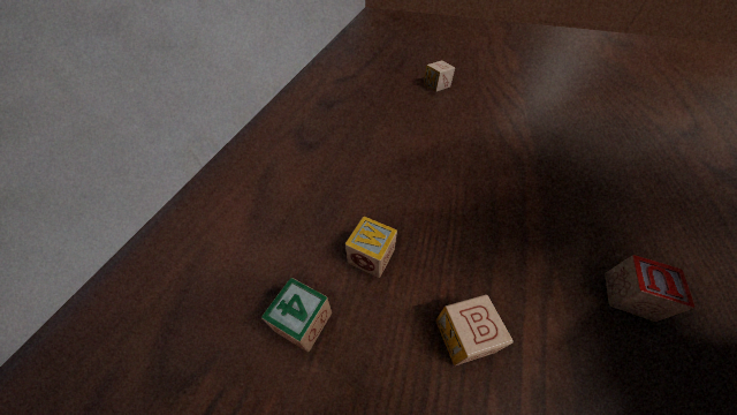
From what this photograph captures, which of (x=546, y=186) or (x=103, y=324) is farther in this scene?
(x=546, y=186)

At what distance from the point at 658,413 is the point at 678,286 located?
7.9 centimetres

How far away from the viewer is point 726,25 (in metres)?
0.51

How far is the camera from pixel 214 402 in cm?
15.6

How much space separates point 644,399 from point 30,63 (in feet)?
1.35

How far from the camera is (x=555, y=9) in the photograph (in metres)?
0.57

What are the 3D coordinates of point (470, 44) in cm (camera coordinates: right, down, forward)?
(20.0, -32.0, 51.7)

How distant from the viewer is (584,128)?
33.8cm

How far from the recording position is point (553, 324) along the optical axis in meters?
0.19

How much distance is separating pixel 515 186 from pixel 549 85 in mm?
254

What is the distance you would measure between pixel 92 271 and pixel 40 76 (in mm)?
138

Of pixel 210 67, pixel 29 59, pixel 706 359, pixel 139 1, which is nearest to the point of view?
pixel 29 59

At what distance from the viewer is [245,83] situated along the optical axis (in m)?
0.32

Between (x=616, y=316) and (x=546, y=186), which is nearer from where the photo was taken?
(x=616, y=316)

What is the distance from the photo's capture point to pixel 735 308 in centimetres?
19.4

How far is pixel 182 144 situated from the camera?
257mm

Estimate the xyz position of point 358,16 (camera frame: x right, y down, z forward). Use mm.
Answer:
(-23, -450, 622)

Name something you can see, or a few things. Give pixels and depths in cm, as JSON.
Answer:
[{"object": "block", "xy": [468, 341], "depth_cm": 15.1}]
